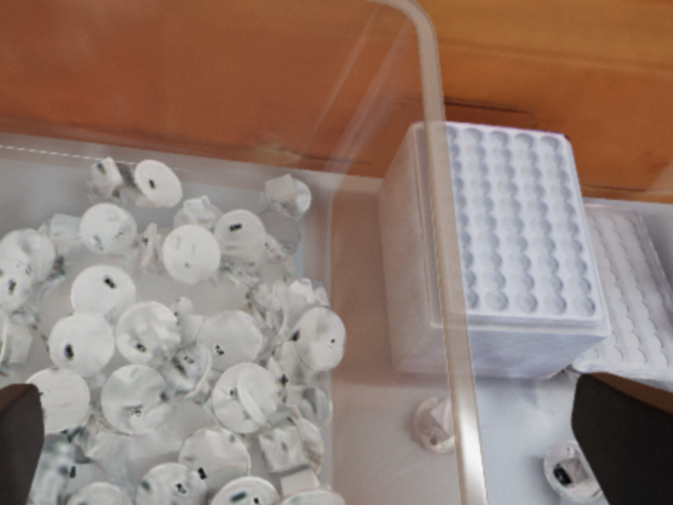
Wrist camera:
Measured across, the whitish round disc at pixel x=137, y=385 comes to 29 mm.
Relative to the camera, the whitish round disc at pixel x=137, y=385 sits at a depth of 318 mm.
